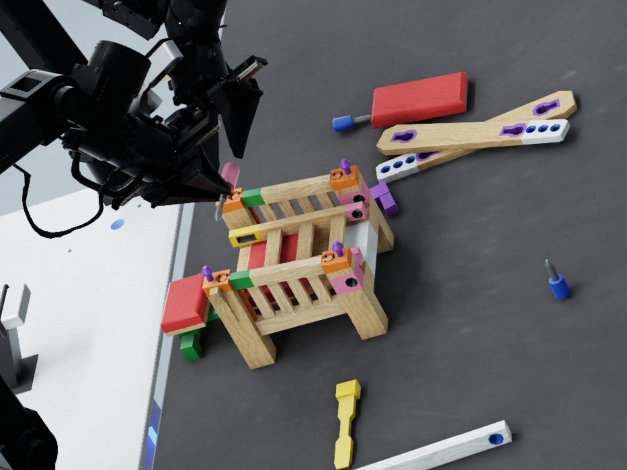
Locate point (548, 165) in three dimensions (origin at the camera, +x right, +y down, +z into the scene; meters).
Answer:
(0.270, -0.080, 2.985)

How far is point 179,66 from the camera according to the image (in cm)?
290.9

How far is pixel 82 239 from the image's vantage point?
325.0 cm

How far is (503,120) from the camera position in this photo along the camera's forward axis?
3.070 m

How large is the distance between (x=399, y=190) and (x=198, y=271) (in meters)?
0.262

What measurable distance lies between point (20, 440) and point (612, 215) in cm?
69.5

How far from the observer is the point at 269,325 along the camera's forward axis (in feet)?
9.483

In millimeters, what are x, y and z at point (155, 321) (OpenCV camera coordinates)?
(-186, 101, 3054)

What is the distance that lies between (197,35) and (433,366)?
0.466 meters

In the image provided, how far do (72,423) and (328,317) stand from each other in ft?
1.089

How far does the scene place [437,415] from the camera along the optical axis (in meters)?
2.737

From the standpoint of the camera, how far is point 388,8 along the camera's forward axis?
337.9cm

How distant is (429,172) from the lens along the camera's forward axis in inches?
120.89

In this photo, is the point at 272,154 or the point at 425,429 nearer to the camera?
the point at 425,429

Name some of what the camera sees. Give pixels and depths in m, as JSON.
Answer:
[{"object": "bar", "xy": [456, 449], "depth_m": 2.664}, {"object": "long flat wooden plank", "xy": [493, 134], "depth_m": 3.040}]

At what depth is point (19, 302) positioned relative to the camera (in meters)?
3.002

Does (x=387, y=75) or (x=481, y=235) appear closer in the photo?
(x=481, y=235)

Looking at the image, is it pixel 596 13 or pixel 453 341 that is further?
pixel 596 13
